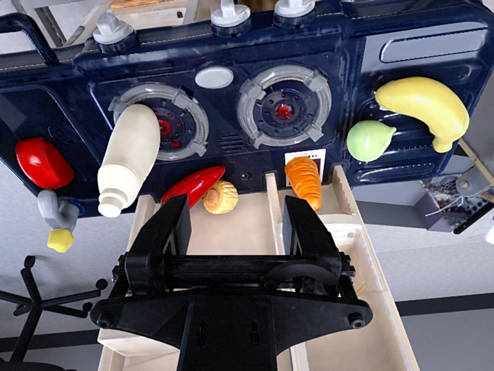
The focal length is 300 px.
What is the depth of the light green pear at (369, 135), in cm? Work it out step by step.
True size ≈ 3.6 cm
Opposite edges: (358, 159), (377, 121)
Apparent size = √((377 − 358)² + (159 − 121)²) = 42 px
Distance = focal length × true size ÷ apparent size = 300 × 3.6 ÷ 42 = 25.7 cm
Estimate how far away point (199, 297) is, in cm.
10.4
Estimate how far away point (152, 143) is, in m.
0.233
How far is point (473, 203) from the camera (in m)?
1.107
